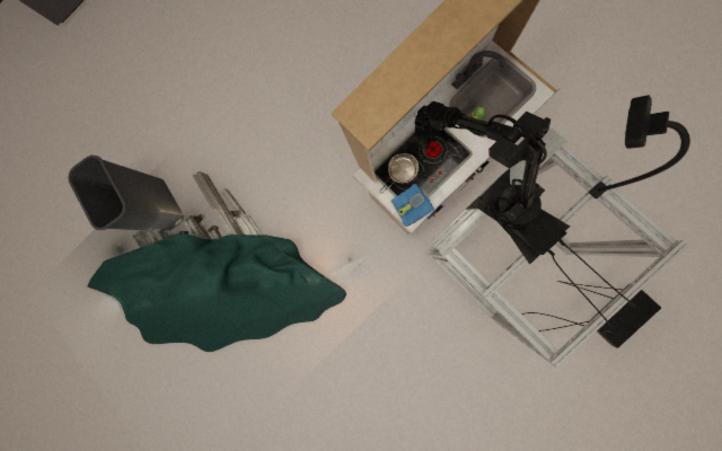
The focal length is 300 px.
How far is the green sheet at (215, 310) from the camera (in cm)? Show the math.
Actual size ≈ 57.9 cm
Edge pixels: (215, 350), (217, 239)
Apparent size = √((217 - 215)² + (350 - 239)²) = 111 px
Depth = focal length × actual size / apparent size = 300 × 57.9 / 111 = 156.5 cm
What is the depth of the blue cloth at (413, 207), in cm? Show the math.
Actual size ≈ 10.3 cm
Edge pixels: (402, 192), (421, 218)
Apparent size = √((421 - 402)² + (218 - 192)²) = 32 px
Depth = focal length × actual size / apparent size = 300 × 10.3 / 32 = 96.6 cm
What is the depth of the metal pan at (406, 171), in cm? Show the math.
Actual size ≈ 9.6 cm
Edge pixels: (403, 152), (403, 182)
Apparent size = 182 - 152 = 30 px
Depth = focal length × actual size / apparent size = 300 × 9.6 / 30 = 96.0 cm
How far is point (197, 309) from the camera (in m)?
1.488
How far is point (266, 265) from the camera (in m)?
1.475
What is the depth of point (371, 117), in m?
0.598
